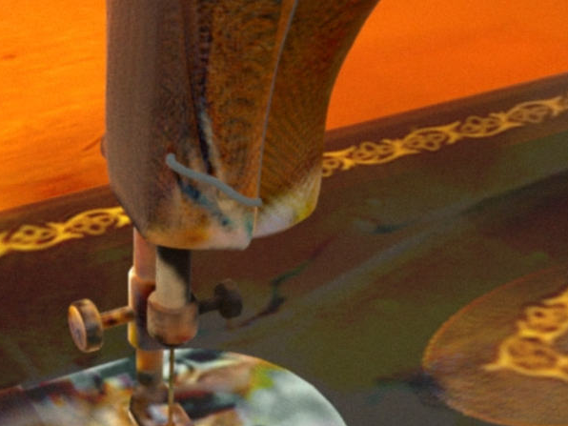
Checking pixel column 260, row 294 against the sewing machine needle bar at column 175, row 302, the one with less depth is the sewing machine needle bar at column 175, row 302.
Checking pixel column 239, row 329 against pixel column 142, row 189, the one with less depth is pixel column 142, row 189.
Pixel column 117, row 7 lies at roughly 16.0 in from the camera.
In this image, the depth of pixel column 272, row 415 is roughly 18.3 in.
The distance from the camera to pixel column 243, row 235 is 16.1 in.
Pixel column 173, row 194 sits 16.0 in from the camera.
Taking depth into account, the sewing machine needle bar at column 175, row 302 and pixel column 272, row 415 are 1.8 in apart.
